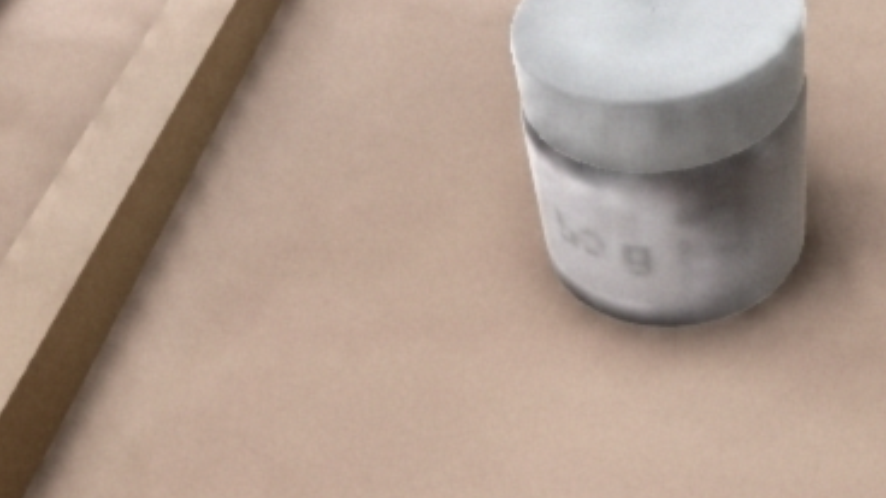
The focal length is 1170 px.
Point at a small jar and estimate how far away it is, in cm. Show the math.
Pixel: (752, 215)
Opposite edges: (541, 220), (806, 195)
Apparent span = sqrt((806 - 541)**2 + (220 - 195)**2) = 266 px
True span ~ 4.8 cm
Distance from the camera = focal length * true span / apparent span = 1170 * 4.8 / 266 = 21.1 cm
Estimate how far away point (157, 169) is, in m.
0.267
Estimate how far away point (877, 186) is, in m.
0.234
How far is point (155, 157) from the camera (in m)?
0.266
